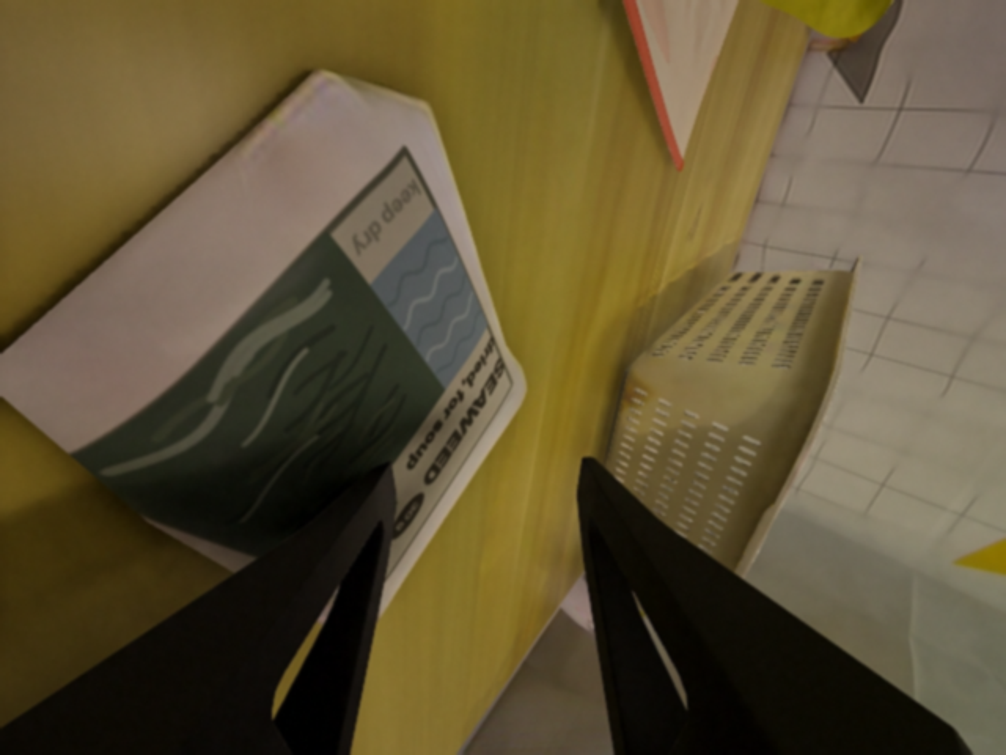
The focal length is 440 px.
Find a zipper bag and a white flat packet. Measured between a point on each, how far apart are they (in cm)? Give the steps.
Zipper bag: pixel (681, 62), depth ≈ 18.7 cm
White flat packet: pixel (209, 433), depth ≈ 7.2 cm
Gap across the image ≈ 19.0 cm
Depth gap = 18.7 - 7.2 = 11.5 cm
Total distance = √(gap across the image² + depth gap²) = √(19.0² + 11.5²) = 22.2 cm
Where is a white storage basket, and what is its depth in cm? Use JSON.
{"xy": [676, 375], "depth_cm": 26.1}
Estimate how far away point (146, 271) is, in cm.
6.2
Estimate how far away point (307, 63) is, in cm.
7.5
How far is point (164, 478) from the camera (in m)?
0.071
